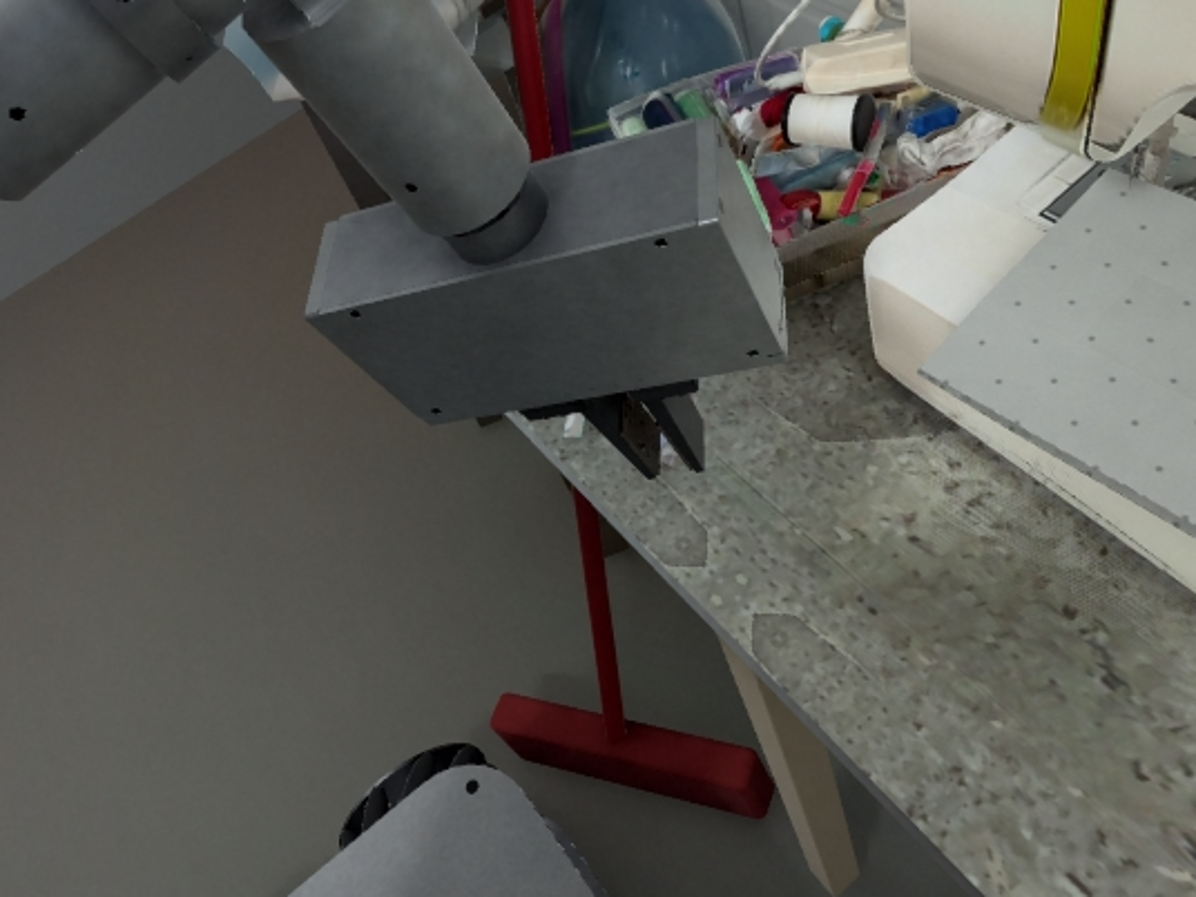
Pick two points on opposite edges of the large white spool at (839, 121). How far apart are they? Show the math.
True span ≈ 4.7 cm
Opposite edges: (781, 120), (872, 123)
Span in pixels = √((872 − 781)² + (123 − 120)²) = 91 px
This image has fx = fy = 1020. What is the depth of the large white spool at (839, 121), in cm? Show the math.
Depth = focal length × true span ÷ span in pixels = 1020 × 4.7 ÷ 91 = 52.7 cm
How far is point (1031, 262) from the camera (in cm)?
41.5
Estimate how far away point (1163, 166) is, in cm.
40.9
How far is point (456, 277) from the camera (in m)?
0.328
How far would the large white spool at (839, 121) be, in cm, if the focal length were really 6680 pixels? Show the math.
Depth = focal length × true span ÷ span in pixels = 6680 × 4.7 ÷ 91 = 345.0 cm
